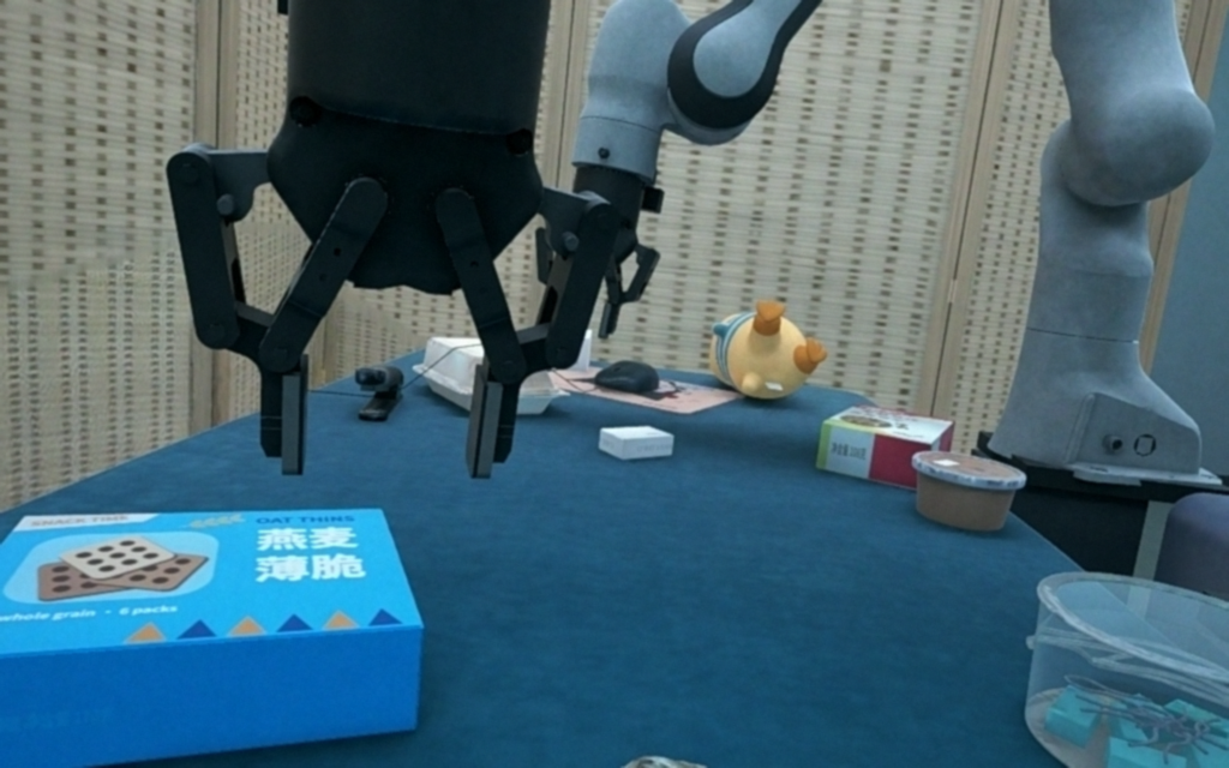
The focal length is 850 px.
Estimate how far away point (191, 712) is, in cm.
30.6
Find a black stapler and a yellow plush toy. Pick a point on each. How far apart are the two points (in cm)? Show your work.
Black stapler: pixel (382, 407), depth ≈ 87.2 cm
Yellow plush toy: pixel (749, 348), depth ≈ 114.8 cm
Offset across the image ≈ 42.7 cm
Depth offset = 114.8 − 87.2 = 27.6 cm
Straight-line distance = √(offset across the image² + depth offset²) = √(42.7² + 27.6²) = 50.8 cm
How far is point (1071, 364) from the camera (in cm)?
88.3
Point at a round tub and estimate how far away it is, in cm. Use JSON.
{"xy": [964, 501], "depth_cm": 68.1}
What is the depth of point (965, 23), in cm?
163.9
